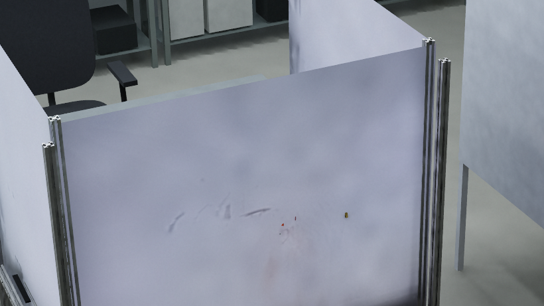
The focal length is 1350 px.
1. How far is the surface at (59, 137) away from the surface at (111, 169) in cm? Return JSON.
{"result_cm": 20}
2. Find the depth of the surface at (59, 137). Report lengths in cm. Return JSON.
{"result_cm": 382}
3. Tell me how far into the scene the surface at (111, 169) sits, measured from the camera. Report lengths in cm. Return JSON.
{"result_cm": 394}
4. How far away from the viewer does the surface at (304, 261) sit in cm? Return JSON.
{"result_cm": 439}
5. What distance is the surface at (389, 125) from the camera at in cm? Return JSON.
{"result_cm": 430}
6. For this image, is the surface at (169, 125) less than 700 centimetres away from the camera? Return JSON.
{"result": true}
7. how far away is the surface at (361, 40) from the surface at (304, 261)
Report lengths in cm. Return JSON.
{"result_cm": 84}
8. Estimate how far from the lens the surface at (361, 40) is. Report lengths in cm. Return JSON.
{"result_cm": 471}
